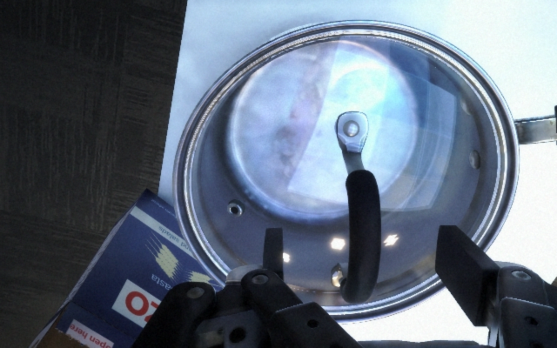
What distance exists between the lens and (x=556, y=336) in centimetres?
8.5

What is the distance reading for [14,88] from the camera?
0.905 metres

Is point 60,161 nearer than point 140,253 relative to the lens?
No

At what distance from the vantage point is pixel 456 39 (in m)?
0.264

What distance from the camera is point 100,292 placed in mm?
217

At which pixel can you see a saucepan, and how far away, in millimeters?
[546, 130], 194 millimeters

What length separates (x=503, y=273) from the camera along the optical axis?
0.116 metres

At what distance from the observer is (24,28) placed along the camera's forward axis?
84.7cm

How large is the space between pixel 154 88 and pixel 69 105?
0.210 metres

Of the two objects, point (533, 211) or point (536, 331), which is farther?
point (533, 211)

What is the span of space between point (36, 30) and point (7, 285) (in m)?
0.769

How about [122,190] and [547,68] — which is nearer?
[547,68]

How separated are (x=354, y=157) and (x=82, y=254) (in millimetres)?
1134

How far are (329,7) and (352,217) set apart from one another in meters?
0.162

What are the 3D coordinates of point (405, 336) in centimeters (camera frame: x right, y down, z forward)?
(12.5, 16.0, 38.8)

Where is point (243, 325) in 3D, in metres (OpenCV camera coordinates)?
(-0.010, 0.044, 0.113)

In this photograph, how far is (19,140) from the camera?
0.961 metres

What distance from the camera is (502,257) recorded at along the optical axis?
34.5cm
